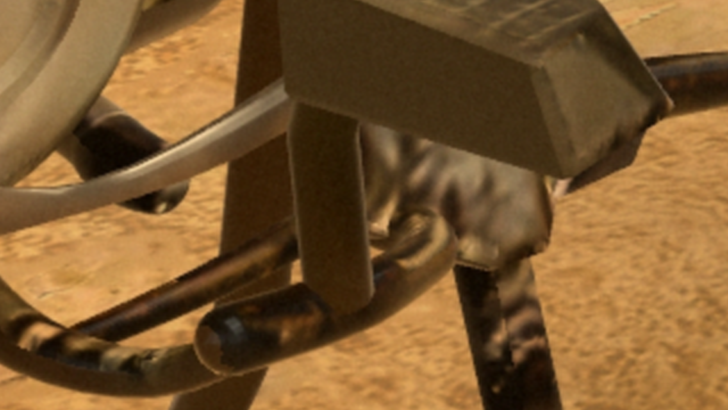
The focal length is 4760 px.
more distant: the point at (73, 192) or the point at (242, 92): The point at (242, 92)
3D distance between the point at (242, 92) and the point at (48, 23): 27cm
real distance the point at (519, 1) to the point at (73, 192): 13cm
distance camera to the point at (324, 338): 107cm
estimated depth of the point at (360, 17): 100cm
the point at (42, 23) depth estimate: 105cm
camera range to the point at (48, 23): 105cm
